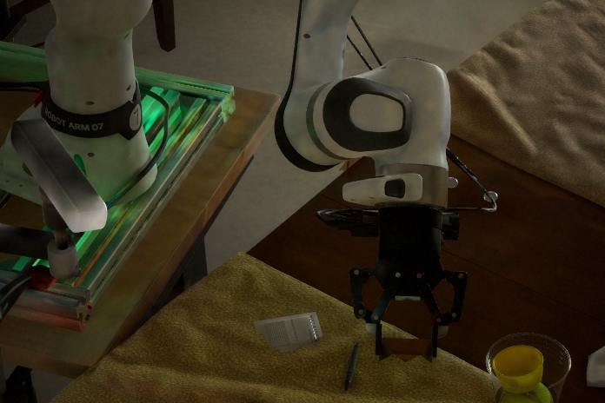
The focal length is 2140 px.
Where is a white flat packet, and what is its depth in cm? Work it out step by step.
Position in the image: (305, 327)
Endpoints: (265, 337), (320, 328)
Size in pixels = sqrt((320 - 265)^2 + (337 - 328)^2) = 56 px
Real size ≈ 7.1 cm
Depth = focal length * real size / size in pixels = 2140 * 7.1 / 56 = 271.3 cm
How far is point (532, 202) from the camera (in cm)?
286.4
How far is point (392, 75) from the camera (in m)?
2.530
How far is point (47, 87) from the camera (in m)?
2.767
